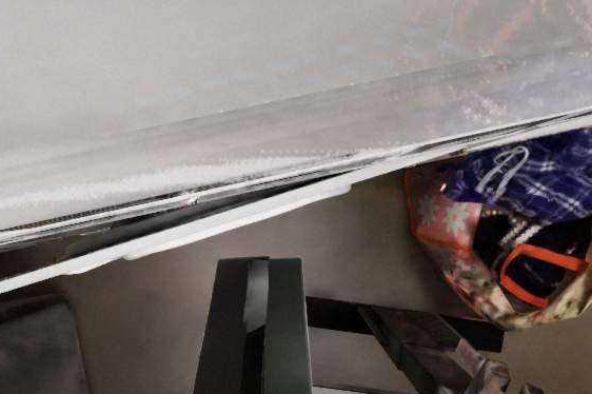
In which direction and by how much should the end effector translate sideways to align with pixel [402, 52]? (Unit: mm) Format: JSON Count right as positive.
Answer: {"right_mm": 20}
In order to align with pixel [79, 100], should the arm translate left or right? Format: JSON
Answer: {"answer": "left"}
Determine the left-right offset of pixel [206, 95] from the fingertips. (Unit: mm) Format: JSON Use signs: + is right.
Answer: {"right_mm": -9}
